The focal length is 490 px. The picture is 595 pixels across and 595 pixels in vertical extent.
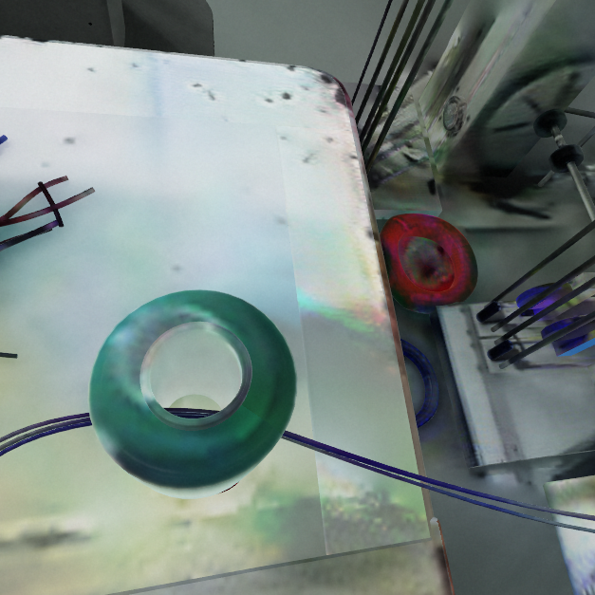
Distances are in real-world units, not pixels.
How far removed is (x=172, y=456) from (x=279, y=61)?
1603mm

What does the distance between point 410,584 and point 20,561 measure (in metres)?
0.13

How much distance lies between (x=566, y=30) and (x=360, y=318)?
109.8 centimetres

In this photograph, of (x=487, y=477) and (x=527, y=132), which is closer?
(x=487, y=477)

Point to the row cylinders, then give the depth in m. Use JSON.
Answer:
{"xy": [592, 564], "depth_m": 0.160}

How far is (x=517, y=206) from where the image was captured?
1467 millimetres

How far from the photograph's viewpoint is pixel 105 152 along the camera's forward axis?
0.752ft

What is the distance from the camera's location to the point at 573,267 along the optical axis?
1.41 m

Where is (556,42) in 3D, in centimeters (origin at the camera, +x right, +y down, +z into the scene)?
(54.3, -53.4, 103.1)

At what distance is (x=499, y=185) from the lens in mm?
1489

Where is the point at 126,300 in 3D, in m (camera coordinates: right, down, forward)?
(-0.068, 0.001, 0.201)

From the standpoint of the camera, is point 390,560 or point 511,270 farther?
point 511,270

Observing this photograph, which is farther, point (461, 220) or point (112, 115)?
point (461, 220)

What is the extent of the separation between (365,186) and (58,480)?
0.18m

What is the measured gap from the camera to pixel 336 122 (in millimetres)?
265

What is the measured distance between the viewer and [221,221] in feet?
0.74

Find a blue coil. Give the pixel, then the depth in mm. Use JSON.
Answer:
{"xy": [425, 371], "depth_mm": 1150}

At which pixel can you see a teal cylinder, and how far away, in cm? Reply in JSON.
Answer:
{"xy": [178, 352], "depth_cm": 13.6}

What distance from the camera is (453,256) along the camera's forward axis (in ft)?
4.29

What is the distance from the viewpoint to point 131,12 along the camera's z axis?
884 millimetres
